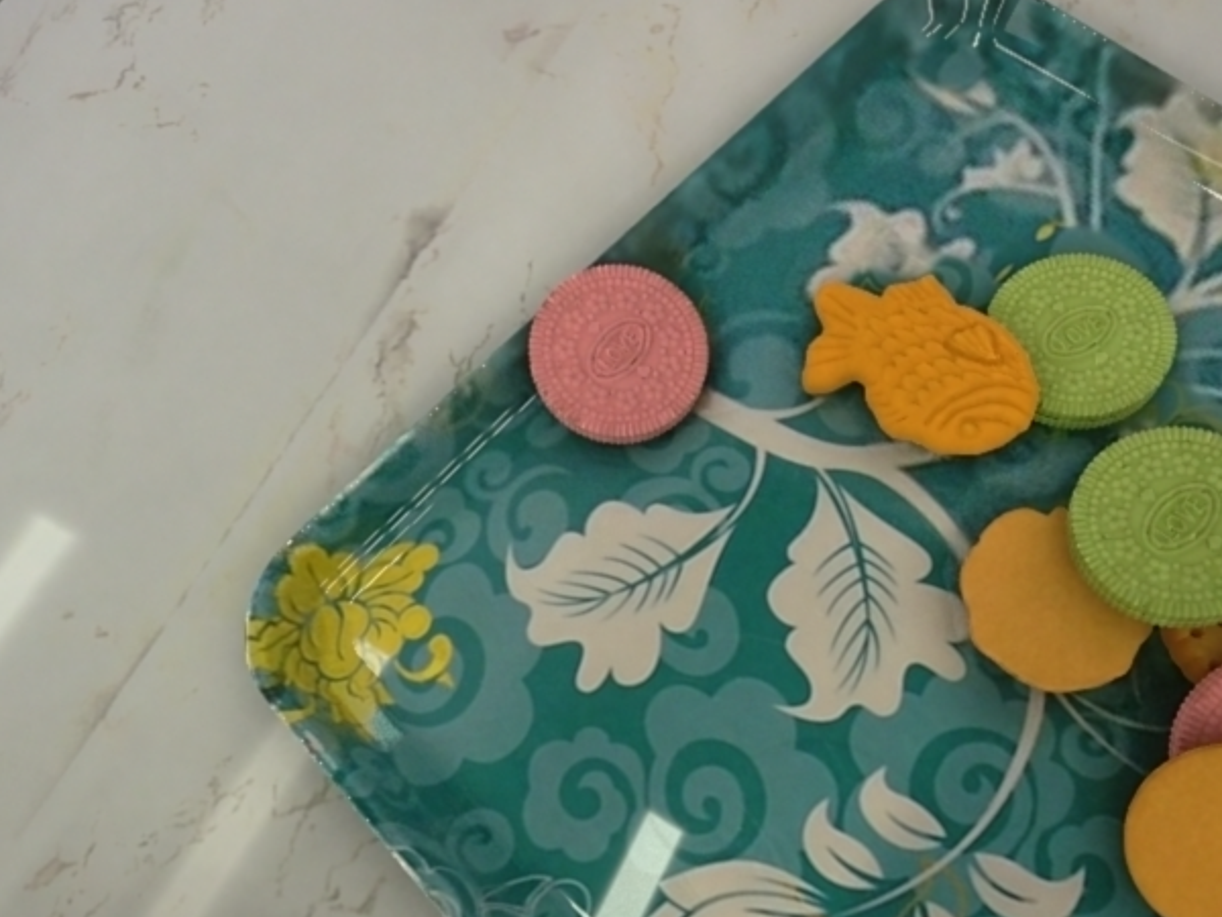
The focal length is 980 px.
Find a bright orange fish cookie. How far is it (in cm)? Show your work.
Location: (970, 361)
Edges: (884, 430), (953, 301)
Span in the image = √((953 - 884)² + (430 - 301)²) = 146 px
True span ≈ 3.5 cm
Depth = focal length · true span / span in the image = 980 · 3.5 / 146 = 23.5 cm
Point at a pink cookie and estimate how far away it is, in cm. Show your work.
Location: (591, 353)
Edges: (619, 265), (619, 444)
Span in the image = 444 - 265 = 179 px
True span ≈ 4.5 cm
Depth = focal length · true span / span in the image = 980 · 4.5 / 179 = 24.6 cm
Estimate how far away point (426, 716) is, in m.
0.237
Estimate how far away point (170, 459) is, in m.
0.274
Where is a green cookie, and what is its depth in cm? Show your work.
Location: (1119, 343)
Edges: (1053, 256), (1125, 417)
Span in the image = √((1125 - 1053)² + (417 - 256)²) = 176 px
True span ≈ 4.5 cm
Depth = focal length · true span / span in the image = 980 · 4.5 / 176 = 25.1 cm
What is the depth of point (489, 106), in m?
0.297
